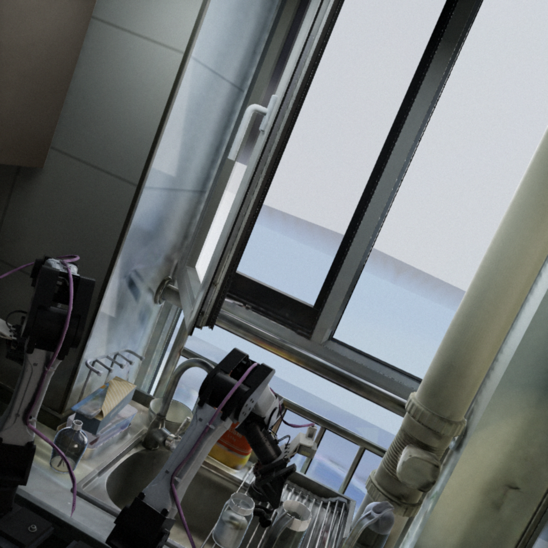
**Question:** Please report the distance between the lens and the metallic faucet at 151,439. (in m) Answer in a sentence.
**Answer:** Relative to the camera, the metallic faucet at 151,439 sits at a depth of 1.49 m.

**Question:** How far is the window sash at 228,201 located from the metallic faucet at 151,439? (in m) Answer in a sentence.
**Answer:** The direct distance between the window sash at 228,201 and the metallic faucet at 151,439 works out to 0.64 m.

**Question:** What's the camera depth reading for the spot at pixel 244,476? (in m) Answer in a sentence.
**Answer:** The spot at pixel 244,476 lies at roughly 1.54 m from the camera.

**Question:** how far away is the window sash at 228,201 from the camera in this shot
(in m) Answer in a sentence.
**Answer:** The distance from the camera to the window sash at 228,201 is 1.52 m.

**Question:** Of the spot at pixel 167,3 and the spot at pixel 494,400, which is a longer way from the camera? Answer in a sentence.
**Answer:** Checking the spot at pixel 167,3 against the spot at pixel 494,400, the farther from the camera turns out to be the spot at pixel 494,400.

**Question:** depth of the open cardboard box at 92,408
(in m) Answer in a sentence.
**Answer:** Judging by eye, the open cardboard box at 92,408 is 1.34 m from the camera.

